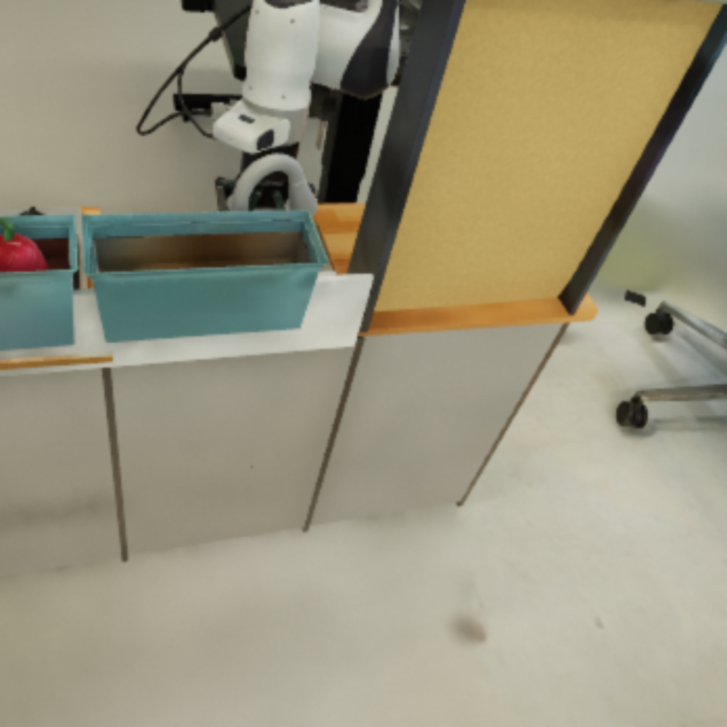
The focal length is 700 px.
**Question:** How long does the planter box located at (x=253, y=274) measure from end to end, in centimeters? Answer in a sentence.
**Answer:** The overall length of the planter box located at (x=253, y=274) works out to 24.9 cm.

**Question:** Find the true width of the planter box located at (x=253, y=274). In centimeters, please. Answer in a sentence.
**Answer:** Side to side, the width of the planter box located at (x=253, y=274) is about 14.4 cm.

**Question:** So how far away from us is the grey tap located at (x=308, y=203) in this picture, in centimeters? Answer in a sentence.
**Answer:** Seen from the camera, the grey tap located at (x=308, y=203) lies at a depth of 89.0 cm.

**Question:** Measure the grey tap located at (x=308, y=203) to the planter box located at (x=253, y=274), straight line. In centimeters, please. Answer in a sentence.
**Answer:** The straight-line distance between the grey tap located at (x=308, y=203) and the planter box located at (x=253, y=274) is 16.4 cm.

